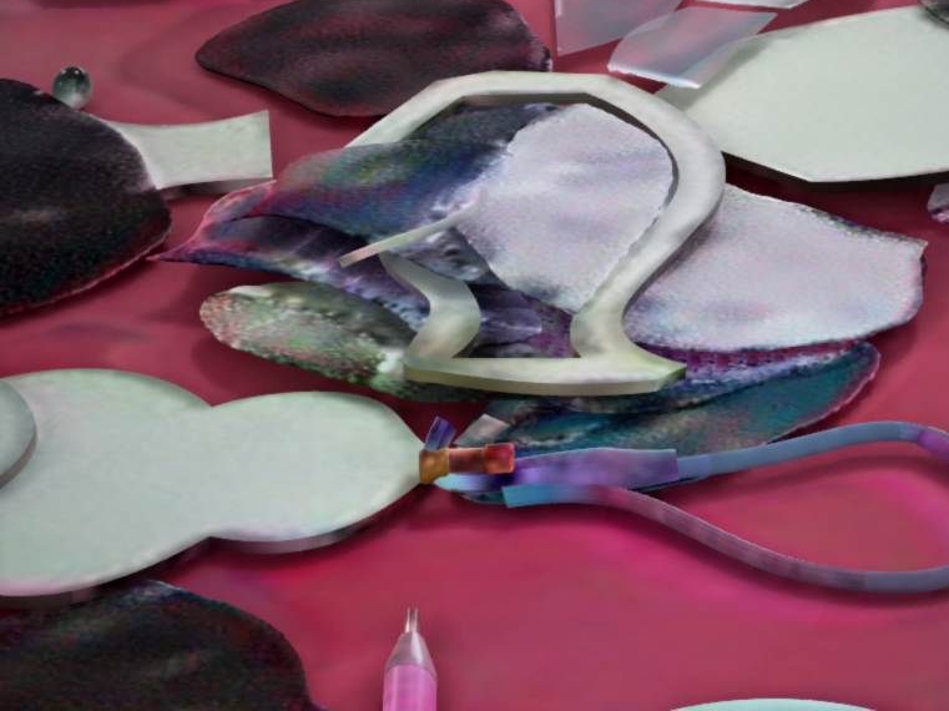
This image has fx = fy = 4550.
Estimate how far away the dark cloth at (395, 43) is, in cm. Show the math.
Physical size ≈ 6.1 cm
Endpoints: (241, 81), (519, 14)
Apparent size = √((519 - 241)² + (81 - 14)²) = 286 px
Distance from the camera = focal length · physical size / apparent size = 4550 · 6.1 / 286 = 97.0 cm
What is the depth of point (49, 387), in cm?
82.2
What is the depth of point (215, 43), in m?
0.947
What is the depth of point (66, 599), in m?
0.763
